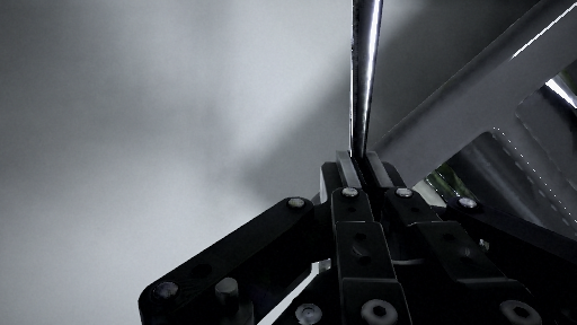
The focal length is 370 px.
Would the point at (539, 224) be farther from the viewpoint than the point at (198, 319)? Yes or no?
yes

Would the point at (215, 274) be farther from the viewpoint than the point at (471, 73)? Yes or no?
no

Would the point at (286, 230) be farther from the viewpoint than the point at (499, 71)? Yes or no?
no

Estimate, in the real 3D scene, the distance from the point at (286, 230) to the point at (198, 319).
0.033 m

